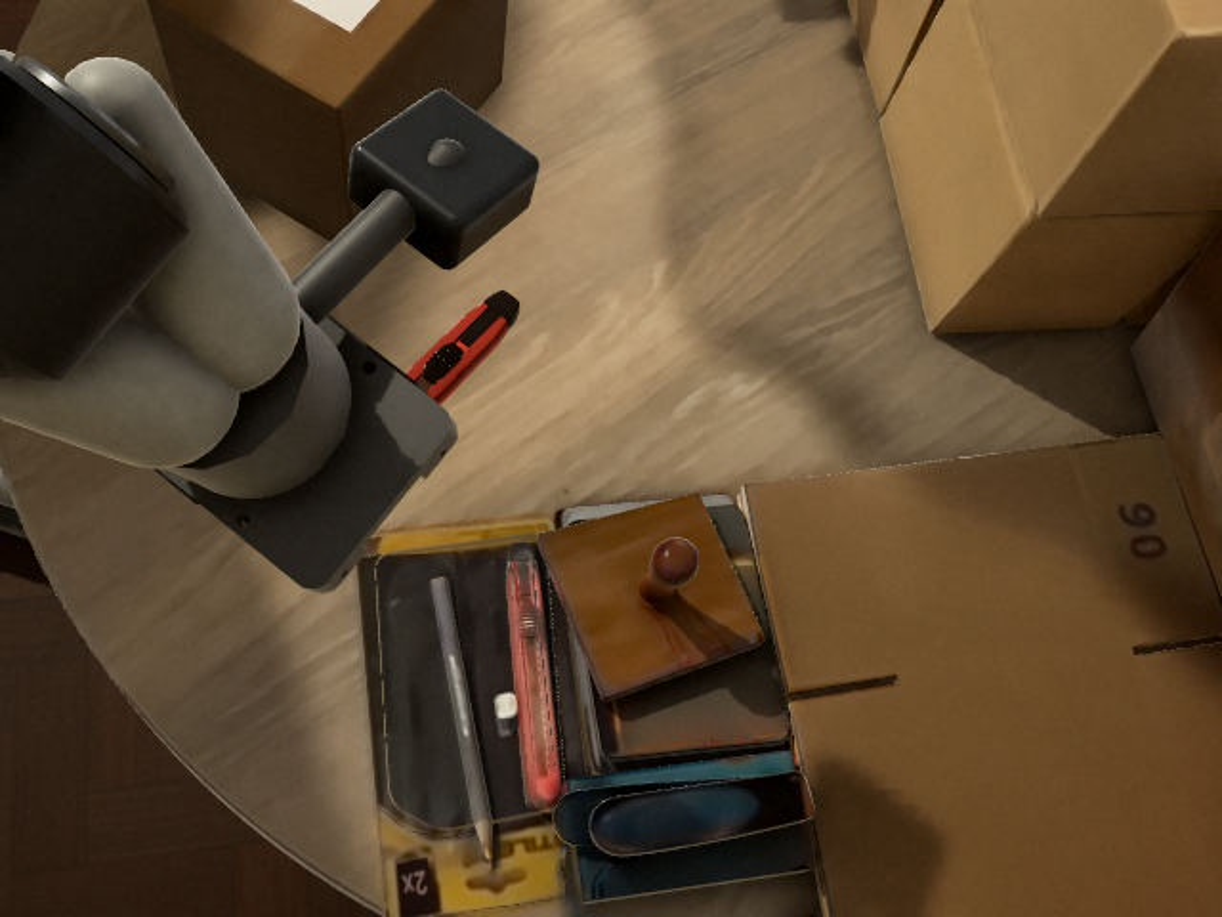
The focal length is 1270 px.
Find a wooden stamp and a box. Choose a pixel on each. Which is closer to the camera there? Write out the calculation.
Wooden stamp: pixel (644, 587), depth ≈ 59.8 cm
Box: pixel (1037, 272), depth ≈ 65.9 cm
Compare the depths: 59.8 < 65.9
Closer to the camera: wooden stamp
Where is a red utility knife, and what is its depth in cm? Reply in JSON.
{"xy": [472, 341], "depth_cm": 49.3}
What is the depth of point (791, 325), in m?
0.712
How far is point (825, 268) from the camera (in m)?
0.730
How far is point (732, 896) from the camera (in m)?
0.591
